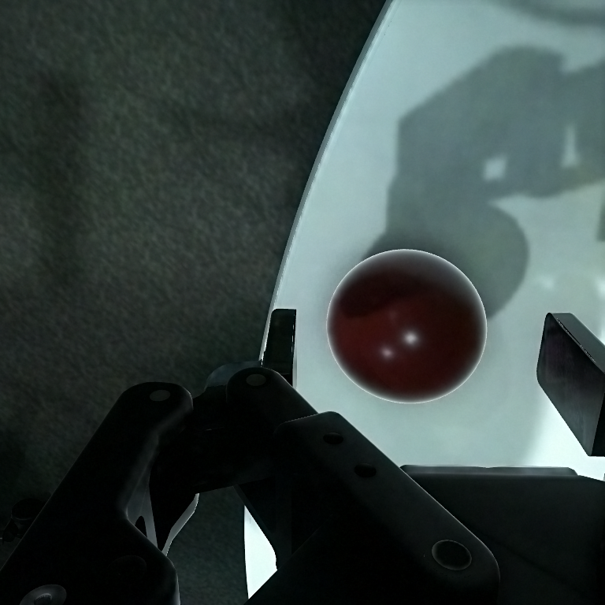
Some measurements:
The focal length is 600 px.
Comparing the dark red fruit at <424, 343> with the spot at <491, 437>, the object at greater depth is the spot at <491, 437>.
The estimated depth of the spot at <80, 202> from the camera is 969mm.
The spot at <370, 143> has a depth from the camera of 208mm.
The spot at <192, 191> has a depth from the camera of 961mm.
